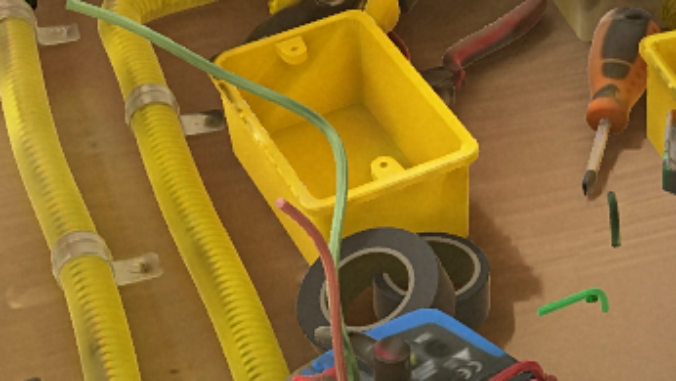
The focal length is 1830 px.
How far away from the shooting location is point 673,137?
65.6 centimetres

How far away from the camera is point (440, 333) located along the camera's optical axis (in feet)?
1.909

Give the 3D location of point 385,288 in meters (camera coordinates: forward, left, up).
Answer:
(0.651, -0.017, -0.035)

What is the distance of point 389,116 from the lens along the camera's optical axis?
2.407 ft

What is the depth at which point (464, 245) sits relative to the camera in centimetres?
66.8

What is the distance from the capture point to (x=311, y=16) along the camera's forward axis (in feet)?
2.588

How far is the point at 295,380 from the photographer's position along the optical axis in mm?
553

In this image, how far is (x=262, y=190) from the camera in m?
0.719

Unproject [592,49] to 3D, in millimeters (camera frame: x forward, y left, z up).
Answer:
(761, -106, 58)

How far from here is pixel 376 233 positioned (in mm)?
652

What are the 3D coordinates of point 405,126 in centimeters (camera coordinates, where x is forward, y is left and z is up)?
(72.0, -2.6, 2.5)

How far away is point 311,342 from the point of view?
2.084 ft
